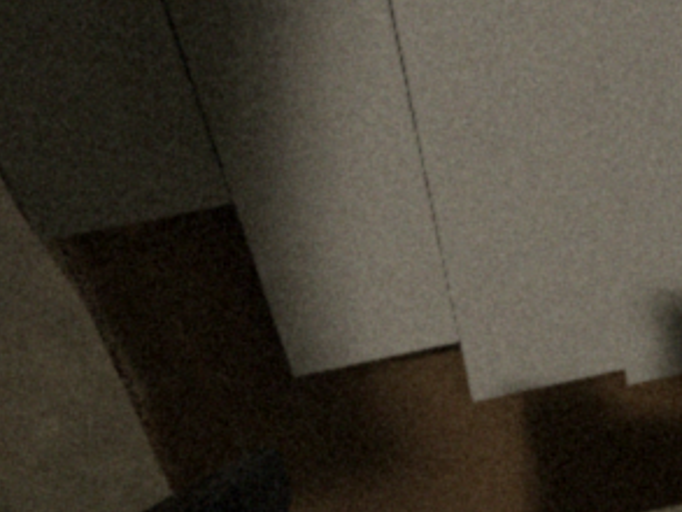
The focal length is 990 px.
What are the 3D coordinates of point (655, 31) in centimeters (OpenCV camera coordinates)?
(6.7, -4.8, 20.2)

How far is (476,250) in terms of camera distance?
0.237 m

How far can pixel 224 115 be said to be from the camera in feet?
0.706

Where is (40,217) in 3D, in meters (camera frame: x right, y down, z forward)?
(-0.063, -0.009, 0.230)

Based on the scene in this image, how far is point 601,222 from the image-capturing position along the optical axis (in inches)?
9.14

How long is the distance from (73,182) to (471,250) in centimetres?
8.9

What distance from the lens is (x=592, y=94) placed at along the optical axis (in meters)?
0.211

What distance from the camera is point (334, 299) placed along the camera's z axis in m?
0.245

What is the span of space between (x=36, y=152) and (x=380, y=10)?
0.254ft

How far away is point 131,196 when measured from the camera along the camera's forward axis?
0.746ft

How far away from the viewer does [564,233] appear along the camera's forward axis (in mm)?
234

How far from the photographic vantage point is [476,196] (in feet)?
0.747

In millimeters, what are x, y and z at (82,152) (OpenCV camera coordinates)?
(-52, -22, 221)

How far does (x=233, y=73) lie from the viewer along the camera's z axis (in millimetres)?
209
